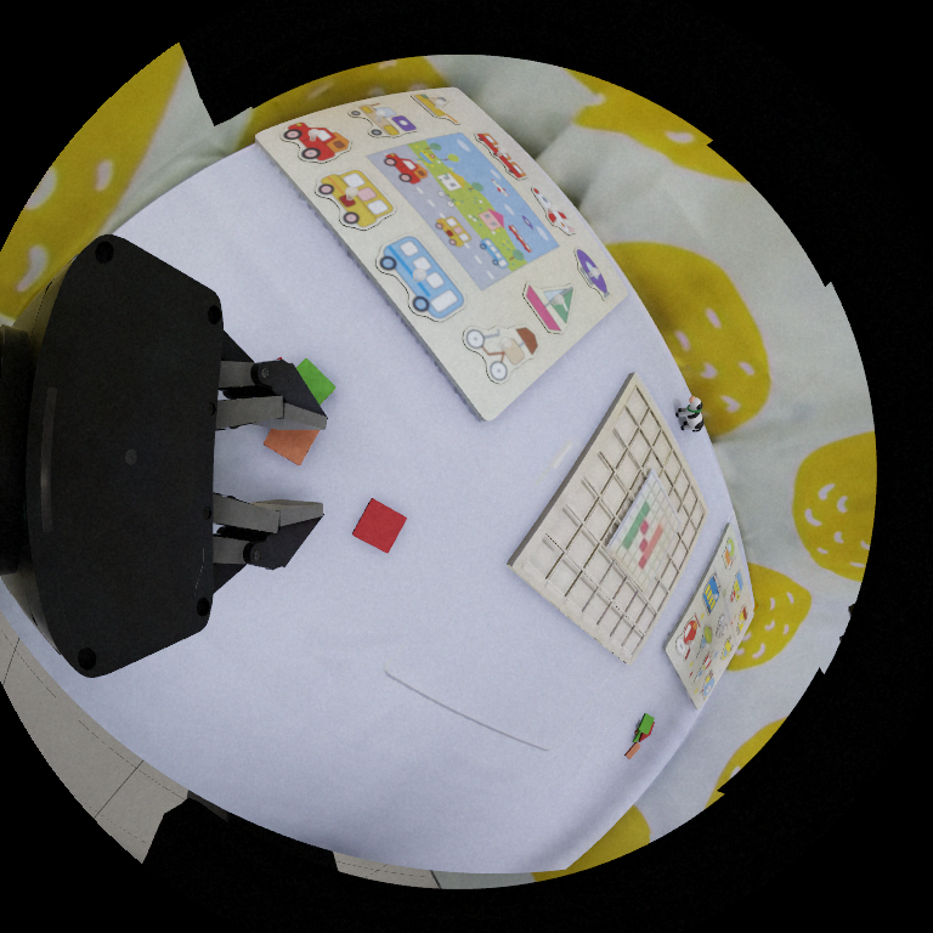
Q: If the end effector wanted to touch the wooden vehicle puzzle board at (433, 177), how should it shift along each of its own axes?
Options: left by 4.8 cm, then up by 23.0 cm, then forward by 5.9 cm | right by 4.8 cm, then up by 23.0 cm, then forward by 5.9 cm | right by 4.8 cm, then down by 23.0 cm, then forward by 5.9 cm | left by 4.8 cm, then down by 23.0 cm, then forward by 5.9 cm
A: right by 4.8 cm, then up by 23.0 cm, then forward by 5.9 cm
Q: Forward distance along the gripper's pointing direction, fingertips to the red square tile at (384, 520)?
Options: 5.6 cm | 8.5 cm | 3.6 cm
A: 5.6 cm
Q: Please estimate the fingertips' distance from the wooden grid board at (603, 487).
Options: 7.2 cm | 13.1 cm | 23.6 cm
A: 23.6 cm
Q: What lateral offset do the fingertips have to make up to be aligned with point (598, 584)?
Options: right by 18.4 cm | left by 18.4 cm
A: right by 18.4 cm
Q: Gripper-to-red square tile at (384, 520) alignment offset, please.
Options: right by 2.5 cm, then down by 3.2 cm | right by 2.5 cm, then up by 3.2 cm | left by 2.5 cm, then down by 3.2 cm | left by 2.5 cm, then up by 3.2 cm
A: right by 2.5 cm, then down by 3.2 cm
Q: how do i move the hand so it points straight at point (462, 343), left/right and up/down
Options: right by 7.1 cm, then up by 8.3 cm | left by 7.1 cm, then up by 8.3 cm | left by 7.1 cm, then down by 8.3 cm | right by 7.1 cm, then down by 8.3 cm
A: right by 7.1 cm, then up by 8.3 cm
